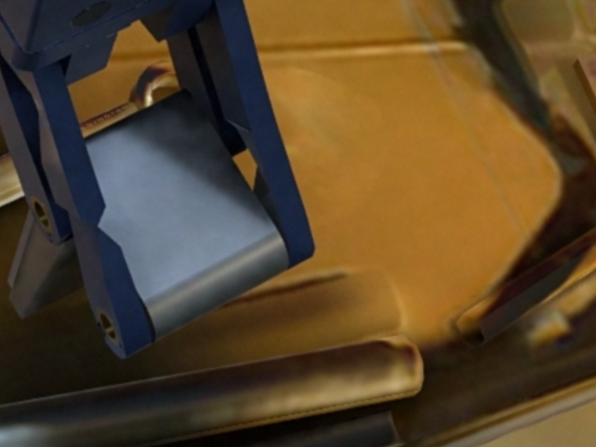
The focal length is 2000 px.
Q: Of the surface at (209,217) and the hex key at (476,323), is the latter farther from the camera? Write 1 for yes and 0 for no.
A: 1
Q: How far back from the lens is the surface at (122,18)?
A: I'd estimate 9.6 inches.
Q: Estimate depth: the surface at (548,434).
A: The depth is 19.6 inches.
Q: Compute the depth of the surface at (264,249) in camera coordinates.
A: About 11.0 inches.
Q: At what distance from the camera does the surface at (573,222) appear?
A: The depth is 18.2 inches.
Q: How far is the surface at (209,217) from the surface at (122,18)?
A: Close to 1.7 inches.
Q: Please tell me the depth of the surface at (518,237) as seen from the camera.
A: It's 17.9 inches away.
